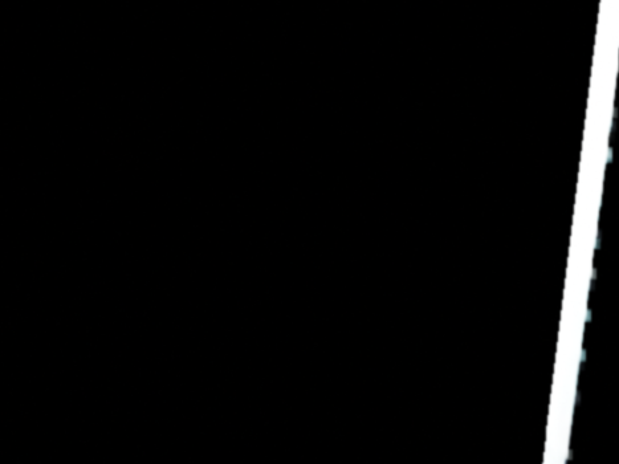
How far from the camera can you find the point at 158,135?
64.6cm

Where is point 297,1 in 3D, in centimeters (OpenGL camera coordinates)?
(-0.8, 15.3, -62.6)

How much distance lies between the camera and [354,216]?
2.141 ft

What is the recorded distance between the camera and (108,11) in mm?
632

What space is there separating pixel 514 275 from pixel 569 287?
75mm

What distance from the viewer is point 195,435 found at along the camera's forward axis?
2.256 ft

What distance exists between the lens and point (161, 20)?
0.632 metres

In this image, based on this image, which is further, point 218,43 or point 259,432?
point 259,432

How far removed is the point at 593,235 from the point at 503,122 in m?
0.105

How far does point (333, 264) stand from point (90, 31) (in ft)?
0.748

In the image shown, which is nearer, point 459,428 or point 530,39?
point 530,39

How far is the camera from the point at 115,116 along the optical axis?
64.5 centimetres

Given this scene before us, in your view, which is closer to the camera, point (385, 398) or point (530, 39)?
point (530, 39)

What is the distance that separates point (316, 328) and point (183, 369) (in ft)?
0.334

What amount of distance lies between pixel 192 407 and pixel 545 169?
307 millimetres

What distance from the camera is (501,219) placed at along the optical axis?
649mm

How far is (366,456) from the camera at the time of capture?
68.7 centimetres

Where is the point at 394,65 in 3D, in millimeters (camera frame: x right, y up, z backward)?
(58, 113, -632)

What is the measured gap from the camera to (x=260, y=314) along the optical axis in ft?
2.193

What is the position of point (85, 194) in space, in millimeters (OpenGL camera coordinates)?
(-156, 26, -656)

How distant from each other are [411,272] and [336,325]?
67mm
